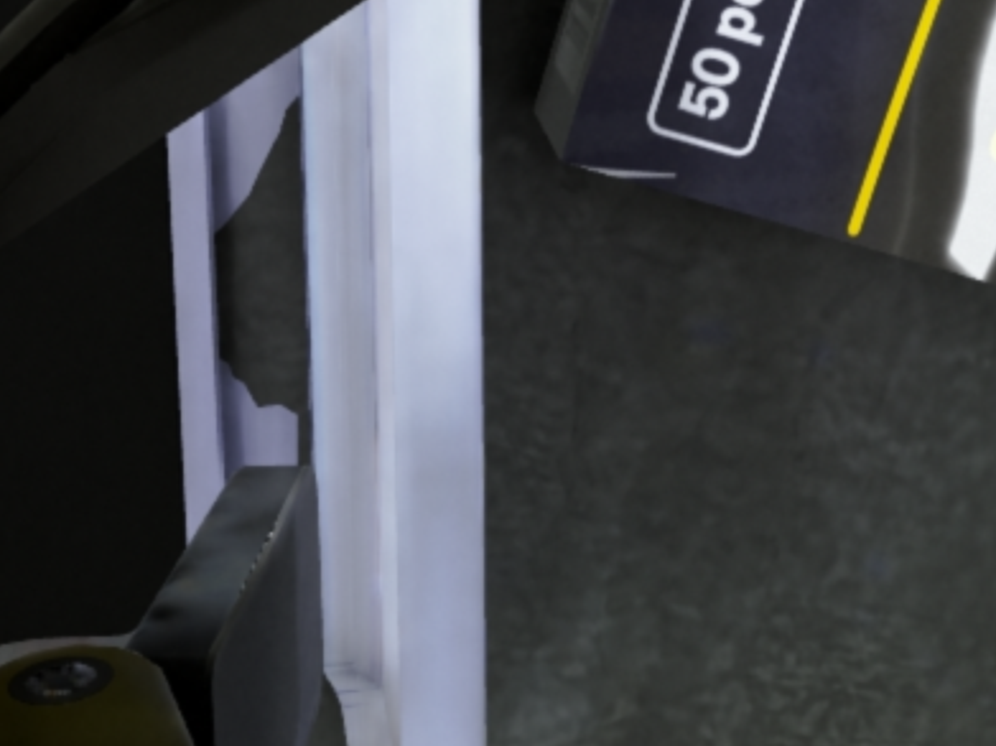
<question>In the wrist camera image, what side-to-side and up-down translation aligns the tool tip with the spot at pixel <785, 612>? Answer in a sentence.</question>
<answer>Aiming the tool tip at the spot at pixel <785, 612> without moving forward requires 3.1 centimetres to the right and 7.6 centimetres down.</answer>
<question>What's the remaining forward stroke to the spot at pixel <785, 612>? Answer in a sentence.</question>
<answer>Counting only the direction the gripper points, the spot at pixel <785, 612> is ahead of the jaw tips by 15.5 centimetres.</answer>
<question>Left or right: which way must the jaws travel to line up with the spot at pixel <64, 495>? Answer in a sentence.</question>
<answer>In this image, the spot at pixel <64, 495> sits on the gripper's left.</answer>
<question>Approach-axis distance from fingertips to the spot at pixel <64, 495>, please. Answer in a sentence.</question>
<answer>The approach-axis offset between the TCP and the spot at pixel <64, 495> is 13.6 centimetres.</answer>
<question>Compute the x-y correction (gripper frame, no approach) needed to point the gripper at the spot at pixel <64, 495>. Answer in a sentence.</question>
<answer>It's 9.6 centimetres to the left and 4.6 centimetres down in the gripper's frame.</answer>
